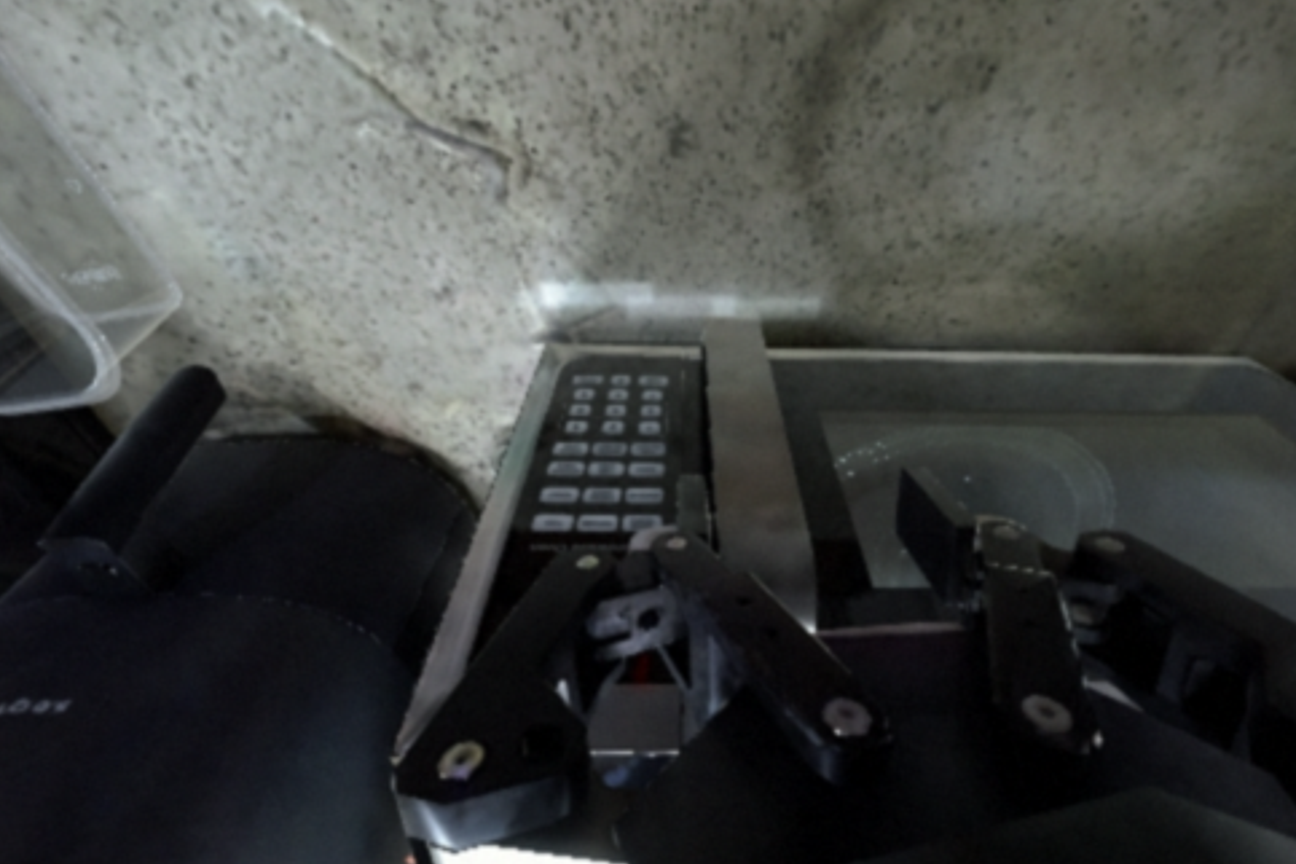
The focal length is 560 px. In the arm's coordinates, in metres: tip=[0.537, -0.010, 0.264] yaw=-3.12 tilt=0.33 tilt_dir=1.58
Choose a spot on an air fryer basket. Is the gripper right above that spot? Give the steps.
Air fryer basket: pixel (156, 478)
Where the gripper would land: (739, 237)
Error right in the image ~ -0.339 m
Error up in the image ~ -0.087 m
Image right, in the arm's axes = (cos(yaw), sin(yaw)) = (cos(-3.12), sin(-3.12)) = (-1.000, -0.022)
Image up, in the arm's axes = (-sin(yaw), cos(yaw)) = (0.022, -1.000)
Move = error right * image right + error up * image up = -0.339 * (-1.000, -0.022) + (-0.087) * (0.022, -1.000) = (0.337, 0.094) m
Target = tip + move = (0.537, -0.010) + (0.337, 0.094) = (0.874, 0.084) m
Distance to move = sqrt(0.337**2 + 0.094**2) = 0.350 m
Lined up (within 0.02 m)? 0.350 >= 0.02, so no
